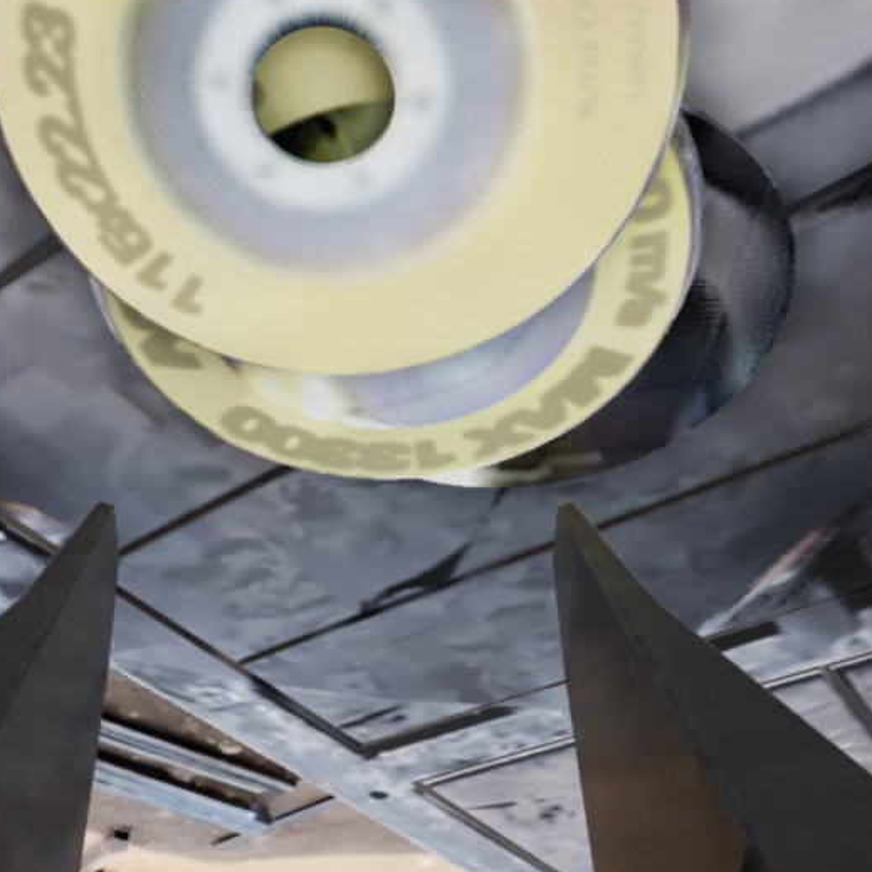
Input: Which way is the yellow sanding disc near (x=545, y=162) from the hand, and how far along each of the hand's axes? Measure in centimetres. Reply in plain English.
Output: You'd move 3.2 cm right, 6.1 cm up and 0.9 cm forward.
Input: How far must I push the gripper forward so the fingertips line up with the surface at (x=493, y=279)? Measure in centimetres. Reply in plain English.
Output: About 1.4 cm along the axis.
Input: How would you describe where the surface at (x=541, y=261) is, relative to the fingers, on all three gripper axes? Measure in centimetres. Reply in plain English.
Output: Head 3.4 cm right, 4.4 cm up and 1.3 cm forward.
Input: Which way, up or down in the wrist camera picture, should the jaws move so they point straight at the surface at (x=619, y=83)? Reply in plain English.
Output: It has to go up to point at the surface at (x=619, y=83).
Input: How far must I translate sideways so my jaws align with the surface at (x=619, y=83)? Measure in centimetres. Reply in plain English.
Output: From here, 4.2 cm right.
Input: How far ahead along the tool axis is the surface at (x=619, y=83) from the TCP? Measure in centimetres. Reply in plain English.
Output: I'd say 0.6 cm.
